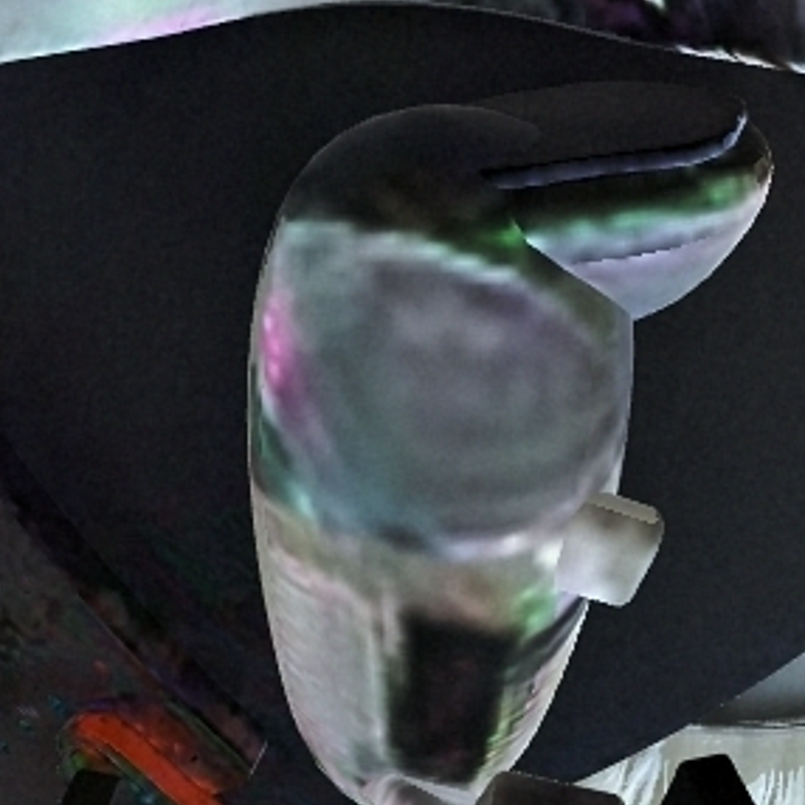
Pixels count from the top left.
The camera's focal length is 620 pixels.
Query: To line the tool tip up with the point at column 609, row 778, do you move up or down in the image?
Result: down
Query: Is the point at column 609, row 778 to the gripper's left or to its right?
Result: right
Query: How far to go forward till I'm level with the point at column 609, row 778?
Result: 22.4 centimetres
